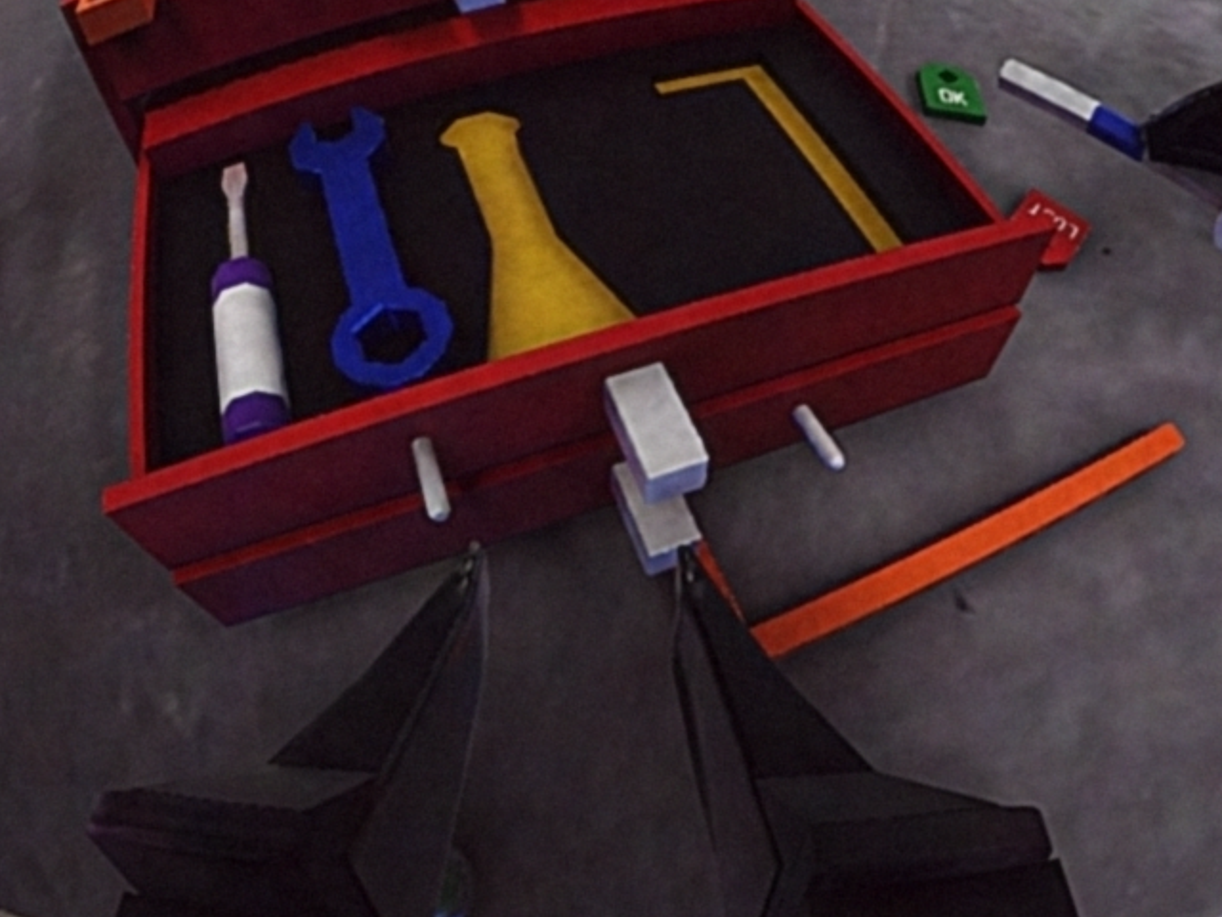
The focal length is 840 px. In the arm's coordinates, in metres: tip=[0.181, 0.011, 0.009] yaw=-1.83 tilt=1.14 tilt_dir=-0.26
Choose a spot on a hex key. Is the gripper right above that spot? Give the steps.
Hex key: at (1062, 104)
Going straight down, the gripper lands at: (596, 687)
Error right in the picture ≈ 0.146 m
Error up in the picture ≈ 0.151 m
Picture right, in the arm's axes = (cos(yaw), sin(yaw)) = (cos(-1.83), sin(-1.83)) = (-0.256, -0.967)
Picture up, in the arm's axes = (-sin(yaw), cos(yaw)) = (0.967, -0.256)
Move = error right × picture right + error up × picture up = 0.146 × (-0.256, -0.967) + 0.151 × (0.967, -0.256) = (0.109, -0.180) m
Target = tip + move = (0.181, 0.011) + (0.109, -0.180) = (0.290, -0.169) m
Length of the move = √(0.109² + (-0.180)²) = 0.210 m
Lined up (within 0.02 m)? 0.210 ≥ 0.02, so no
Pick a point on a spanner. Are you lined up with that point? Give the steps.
Spanner: at (384, 287)
Going straight down, the gripper lands at: (596, 687)
Error right in the picture ≈ -0.050 m
Error up in the picture ≈ 0.077 m
Picture right, in the arm's axes = (cos(yaw), sin(yaw)) = (cos(-1.83), sin(-1.83)) = (-0.256, -0.967)
Picture up, in the arm's axes = (-sin(yaw), cos(yaw)) = (0.967, -0.256)
Move = error right × picture right + error up × picture up = -0.050 × (-0.256, -0.967) + 0.077 × (0.967, -0.256) = (0.087, 0.029) m
Target = tip + move = (0.181, 0.011) + (0.087, 0.029) = (0.268, 0.040) m
Length of the move = √(0.087² + 0.029²) = 0.092 m
Lined up (within 0.02 m)? 0.092 ≥ 0.02, so no
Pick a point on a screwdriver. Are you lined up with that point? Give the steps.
Screwdriver: at (245, 310)
Going straight down, the gripper lands at: (596, 687)
Error right in the picture ≈ -0.087 m
Error up in the picture ≈ 0.071 m
Picture right, in the arm's axes = (cos(yaw), sin(yaw)) = (cos(-1.83), sin(-1.83)) = (-0.256, -0.967)
Picture up, in the arm's axes = (-sin(yaw), cos(yaw)) = (0.967, -0.256)
Move = error right × picture right + error up × picture up = -0.087 × (-0.256, -0.967) + 0.071 × (0.967, -0.256) = (0.091, 0.066) m
Target = tip + move = (0.181, 0.011) + (0.091, 0.066) = (0.272, 0.077) m
Length of the move = √(0.091² + 0.066²) = 0.112 m
Lined up (within 0.02 m)? 0.112 ≥ 0.02, so no
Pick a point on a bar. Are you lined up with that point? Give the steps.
Bar: at (860, 593)
Going straight down, the gripper lands at: (596, 687)
Error right in the picture ≈ 0.074 m
Error up in the picture ≈ 0.023 m
Picture right, in the arm's axes = (cos(yaw), sin(yaw)) = (cos(-1.83), sin(-1.83)) = (-0.256, -0.967)
Picture up, in the arm's axes = (-sin(yaw), cos(yaw)) = (0.967, -0.256)
Move = error right × picture right + error up × picture up = 0.074 × (-0.256, -0.967) + 0.023 × (0.967, -0.256) = (0.003, -0.077) m
Target = tip + move = (0.181, 0.011) + (0.003, -0.077) = (0.184, -0.066) m
Length of the move = √(0.003² + (-0.077)²) = 0.077 m
Lined up (within 0.02 m)? 0.077 ≥ 0.02, so no
